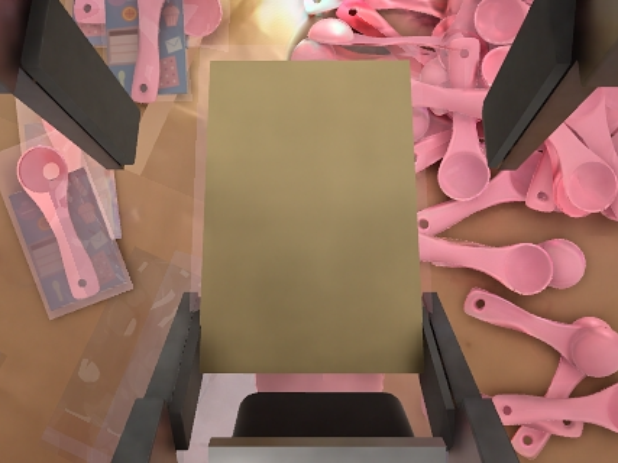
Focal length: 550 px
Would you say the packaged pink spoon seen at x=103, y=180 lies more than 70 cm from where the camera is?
No
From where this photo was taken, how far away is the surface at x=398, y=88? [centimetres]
Around 16.5 cm.
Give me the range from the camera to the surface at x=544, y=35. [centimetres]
Looks like 8.6 cm.
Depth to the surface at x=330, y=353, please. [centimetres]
The camera is 14.7 cm from the surface at x=330, y=353.
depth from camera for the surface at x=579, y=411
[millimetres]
It's 392 mm away.
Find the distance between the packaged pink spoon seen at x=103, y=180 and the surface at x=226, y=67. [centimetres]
Around 27.3 cm, point to point.
